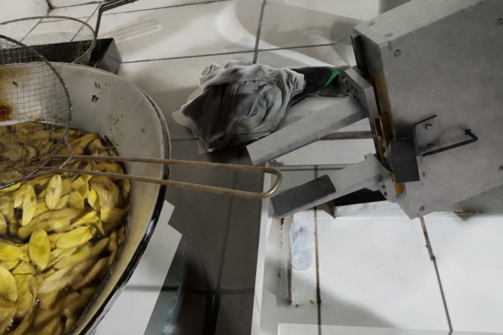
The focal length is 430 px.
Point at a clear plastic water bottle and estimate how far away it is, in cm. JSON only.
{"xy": [304, 254], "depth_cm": 118.0}
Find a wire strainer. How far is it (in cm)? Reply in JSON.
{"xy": [100, 10], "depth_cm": 92.8}
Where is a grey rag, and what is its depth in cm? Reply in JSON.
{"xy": [261, 103], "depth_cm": 79.7}
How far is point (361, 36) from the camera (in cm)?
29.7
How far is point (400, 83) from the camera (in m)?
0.29
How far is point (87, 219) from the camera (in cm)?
46.0
